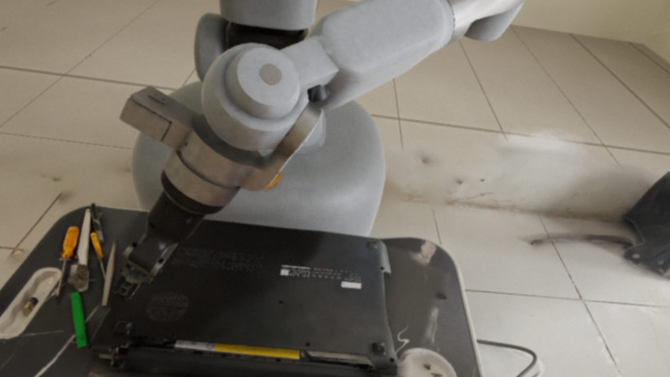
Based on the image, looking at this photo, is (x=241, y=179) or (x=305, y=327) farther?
(x=305, y=327)

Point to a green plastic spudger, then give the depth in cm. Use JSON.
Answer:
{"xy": [81, 323], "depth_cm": 58.4}

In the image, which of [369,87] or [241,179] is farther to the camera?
[369,87]

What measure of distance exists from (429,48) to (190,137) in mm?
260

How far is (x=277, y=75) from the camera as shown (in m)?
0.394

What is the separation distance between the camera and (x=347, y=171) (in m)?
0.953

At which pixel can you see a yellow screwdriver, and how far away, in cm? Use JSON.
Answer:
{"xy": [70, 234], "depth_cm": 68.6}

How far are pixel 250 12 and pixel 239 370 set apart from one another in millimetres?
594

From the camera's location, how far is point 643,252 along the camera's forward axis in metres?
1.189

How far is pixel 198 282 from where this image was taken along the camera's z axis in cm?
62.1

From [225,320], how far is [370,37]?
37.5 centimetres

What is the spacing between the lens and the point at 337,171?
945mm

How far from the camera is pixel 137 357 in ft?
1.765

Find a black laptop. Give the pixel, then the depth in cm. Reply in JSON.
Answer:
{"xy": [320, 290], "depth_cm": 62.8}

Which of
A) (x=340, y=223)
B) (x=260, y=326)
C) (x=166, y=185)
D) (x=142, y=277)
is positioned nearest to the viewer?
(x=166, y=185)

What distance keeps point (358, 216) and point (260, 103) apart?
59.6cm

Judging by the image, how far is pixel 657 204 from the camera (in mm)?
1319

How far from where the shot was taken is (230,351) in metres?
0.553

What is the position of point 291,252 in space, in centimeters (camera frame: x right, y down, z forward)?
(-6.4, 9.5, 68.4)

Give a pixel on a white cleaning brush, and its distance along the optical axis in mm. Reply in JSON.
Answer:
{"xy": [79, 283], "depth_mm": 621}

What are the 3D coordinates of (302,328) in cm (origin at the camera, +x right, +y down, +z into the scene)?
(-4.1, 17.5, 57.4)
